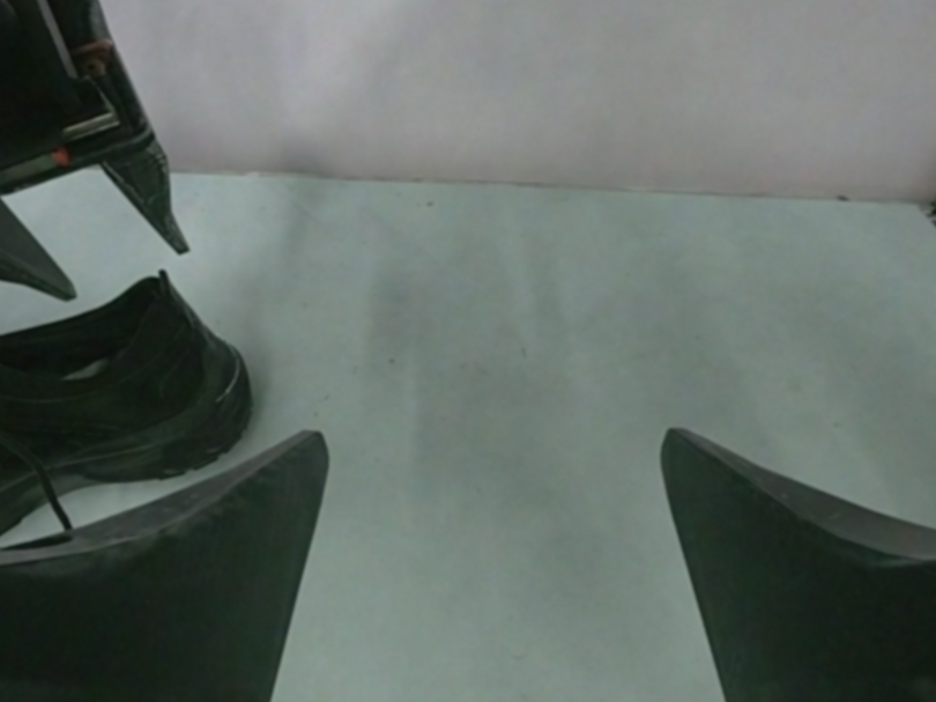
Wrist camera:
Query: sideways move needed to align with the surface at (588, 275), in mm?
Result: 88mm right to line up with the surface at (588, 275).
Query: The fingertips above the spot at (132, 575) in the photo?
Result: Yes.
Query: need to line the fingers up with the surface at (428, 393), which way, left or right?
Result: I'd say left.
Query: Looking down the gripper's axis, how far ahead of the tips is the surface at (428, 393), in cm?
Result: Still 18.4cm.
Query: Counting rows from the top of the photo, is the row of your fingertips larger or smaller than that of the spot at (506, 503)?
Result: The row number is smaller for the fingertips.
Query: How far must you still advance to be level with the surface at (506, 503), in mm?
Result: That'd be 97mm.
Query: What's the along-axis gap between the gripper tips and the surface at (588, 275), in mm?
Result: About 328mm, forward only.
